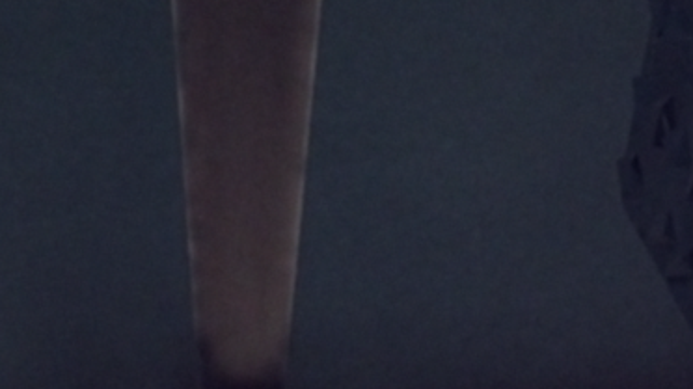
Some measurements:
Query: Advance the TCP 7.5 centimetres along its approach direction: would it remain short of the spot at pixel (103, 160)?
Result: Yes
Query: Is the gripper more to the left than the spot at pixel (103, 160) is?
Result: No
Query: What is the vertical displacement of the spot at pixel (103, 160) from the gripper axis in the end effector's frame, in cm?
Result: down by 5.9
